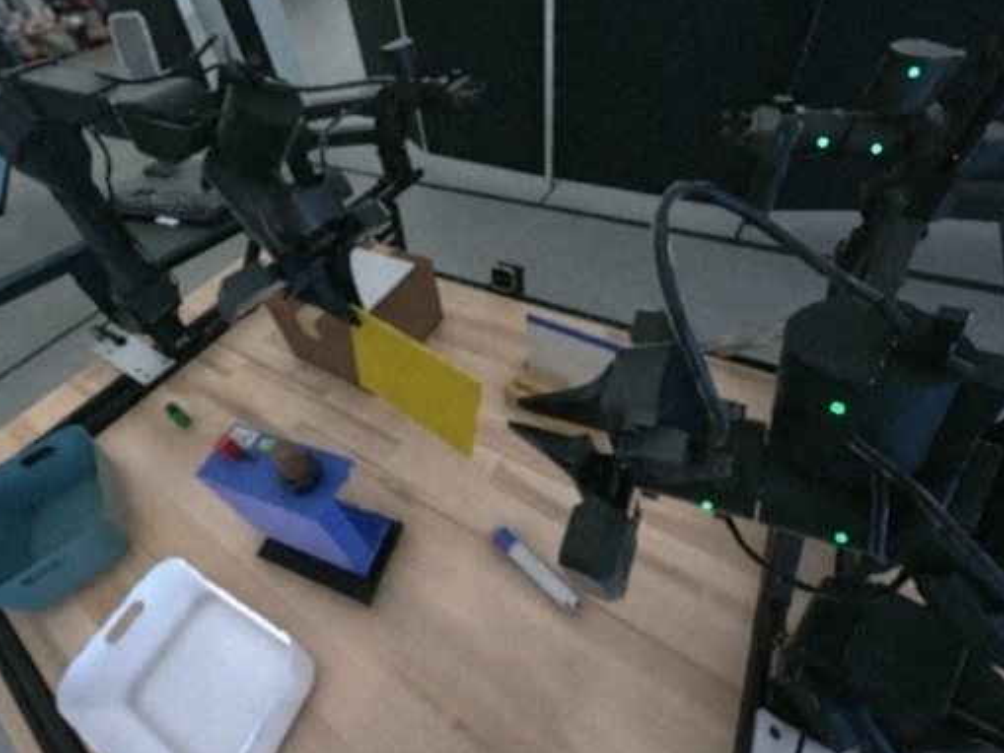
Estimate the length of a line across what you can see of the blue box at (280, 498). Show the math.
Physical size ≈ 22.1 cm
Edge pixels: (203, 464), (394, 549)
Apparent size = sqrt((394 - 203)^2 + (549 - 464)^2) = 209 px
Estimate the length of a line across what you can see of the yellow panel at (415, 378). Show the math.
Physical size ≈ 15.8 cm
Edge pixels: (353, 335), (477, 421)
Apparent size = sqrt((477 - 353)^2 + (421 - 335)^2) = 151 px
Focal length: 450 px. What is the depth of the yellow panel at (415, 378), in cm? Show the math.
Depth = focal length * physical size / apparent size = 450 * 15.8 / 151 = 47.1 cm
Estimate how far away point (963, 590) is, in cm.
16.8
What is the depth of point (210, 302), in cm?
91.6
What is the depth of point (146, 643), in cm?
46.2
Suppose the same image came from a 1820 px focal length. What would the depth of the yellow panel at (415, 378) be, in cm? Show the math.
Depth = focal length * physical size / apparent size = 1820 * 15.8 / 151 = 190.4 cm
